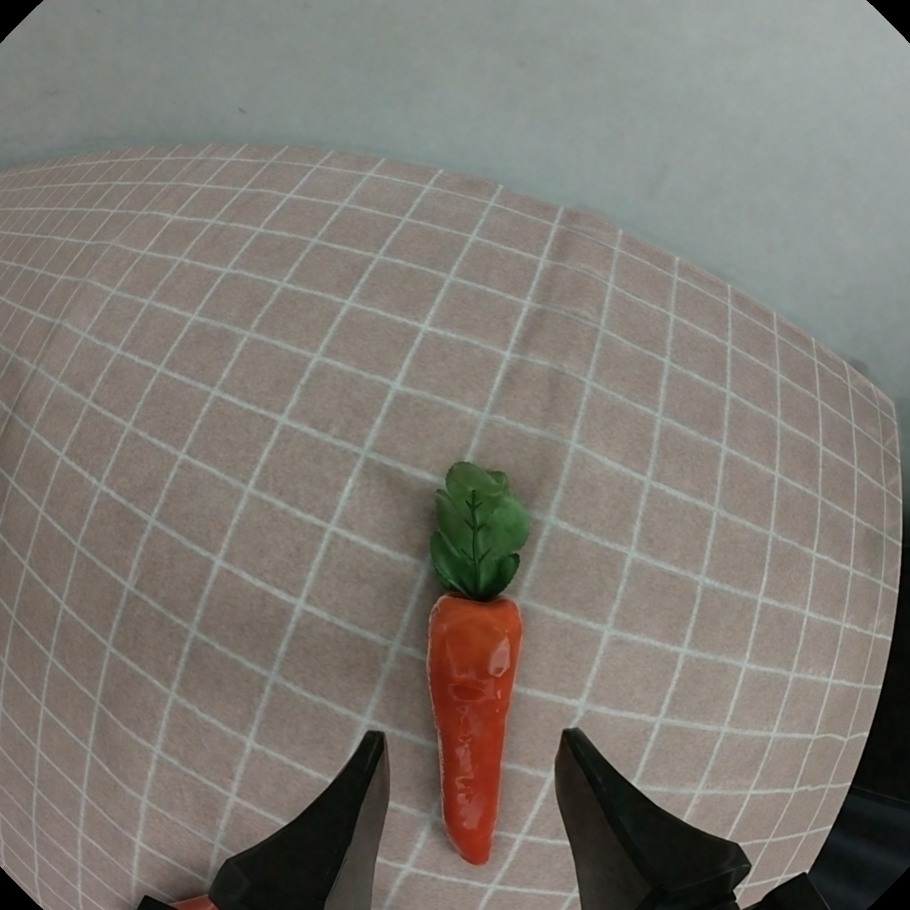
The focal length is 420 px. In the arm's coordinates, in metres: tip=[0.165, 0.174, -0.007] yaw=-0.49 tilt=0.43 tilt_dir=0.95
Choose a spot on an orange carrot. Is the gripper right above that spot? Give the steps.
Orange carrot: at (480, 534)
Where the gripper would land: (464, 720)
Offset right in the image ≈ 0.006 m
Offset up in the image ≈ 0.074 m
Image right, in the arm's axes = (cos(yaw), sin(yaw)) = (cos(-0.49), sin(-0.49)) = (0.882, -0.471)
Image up, in the arm's axes = (-sin(yaw), cos(yaw)) = (0.471, 0.882)
Move = offset right × image right + offset up × image up = 0.006 × (0.882, -0.471) + 0.074 × (0.471, 0.882) = (0.040, 0.062) m
Target = tip + move = (0.165, 0.174) + (0.040, 0.062) = (0.205, 0.236) m
Length of the move = √(0.040² + 0.062²) = 0.074 m
Lined up (within 0.02 m)? 0.074 ≥ 0.02, so no
